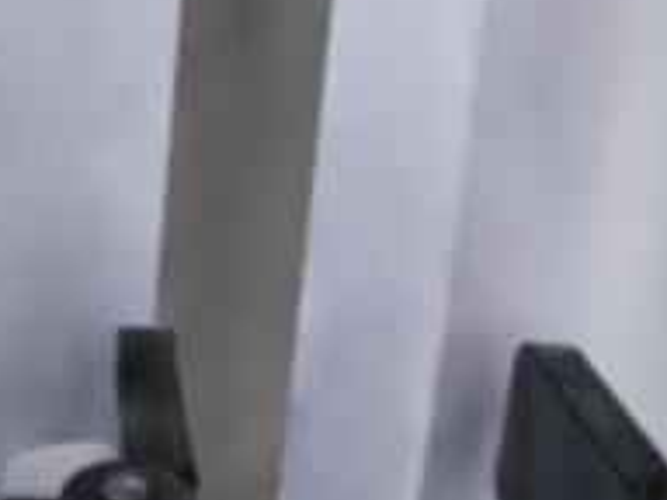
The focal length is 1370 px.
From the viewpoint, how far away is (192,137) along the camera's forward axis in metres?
0.30

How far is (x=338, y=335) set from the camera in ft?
0.55

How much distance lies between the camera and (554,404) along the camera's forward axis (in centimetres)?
16.0

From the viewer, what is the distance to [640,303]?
0.25m

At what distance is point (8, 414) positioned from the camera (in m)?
0.15

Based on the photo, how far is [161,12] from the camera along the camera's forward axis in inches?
6.64

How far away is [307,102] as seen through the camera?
0.28 meters

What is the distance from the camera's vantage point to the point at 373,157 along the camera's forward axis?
16.2 cm

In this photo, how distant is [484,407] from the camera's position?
0.18m
